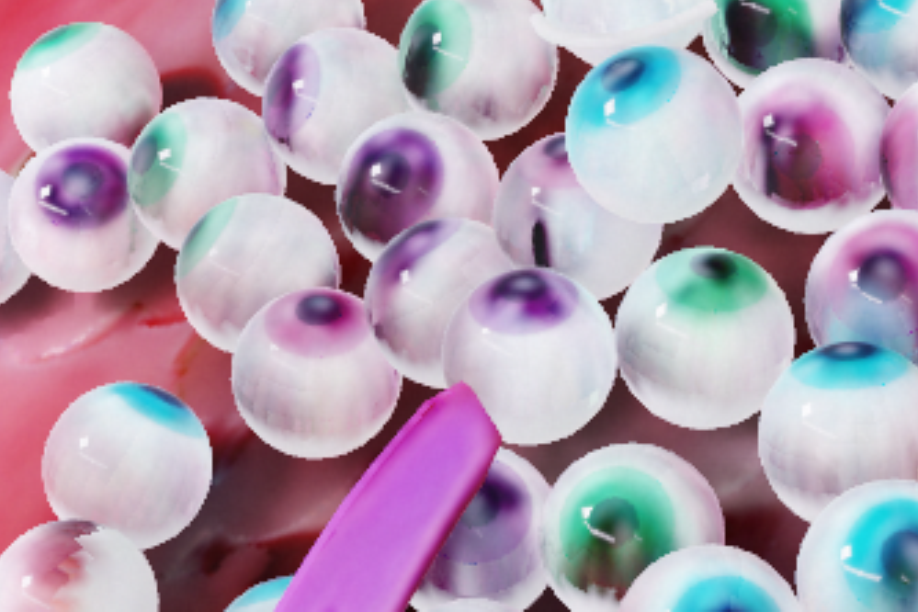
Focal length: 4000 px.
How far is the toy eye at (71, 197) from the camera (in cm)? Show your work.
Actual size ≈ 1.8 cm
Edge pixels: (55, 143), (100, 289)
Apparent size = √((100 - 55)² + (289 - 143)²) = 153 px
Distance = focal length · actual size / apparent size = 4000 · 1.8 / 153 = 47.1 cm
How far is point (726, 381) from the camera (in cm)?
40.3
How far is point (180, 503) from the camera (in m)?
0.437
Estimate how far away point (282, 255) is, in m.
0.447
